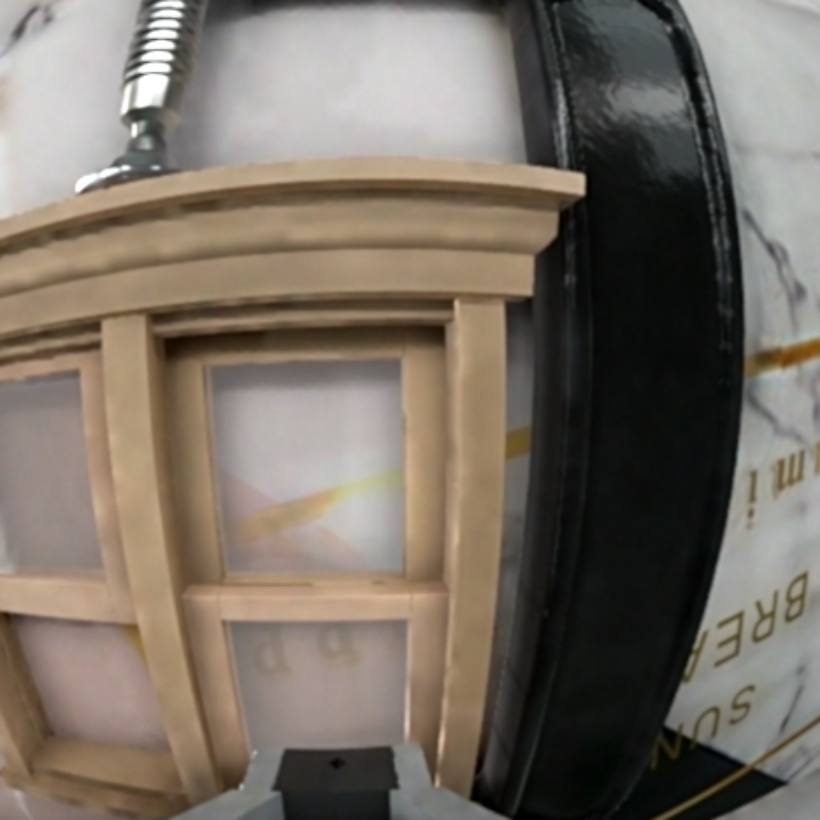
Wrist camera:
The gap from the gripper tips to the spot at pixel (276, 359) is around 8.0 cm.
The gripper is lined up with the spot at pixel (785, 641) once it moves 15.5 cm right and 0.0 cm up.
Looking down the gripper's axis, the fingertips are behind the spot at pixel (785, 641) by 3.8 cm.
